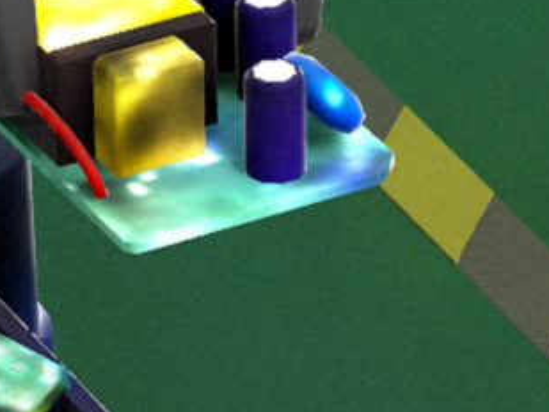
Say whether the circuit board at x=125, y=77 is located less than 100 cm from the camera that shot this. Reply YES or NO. YES.
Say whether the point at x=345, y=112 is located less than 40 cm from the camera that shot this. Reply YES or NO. NO.
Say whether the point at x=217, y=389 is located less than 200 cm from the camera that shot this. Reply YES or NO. NO.
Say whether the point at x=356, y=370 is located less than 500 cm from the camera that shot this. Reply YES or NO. YES.
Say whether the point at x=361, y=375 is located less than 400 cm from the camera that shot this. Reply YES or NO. YES.
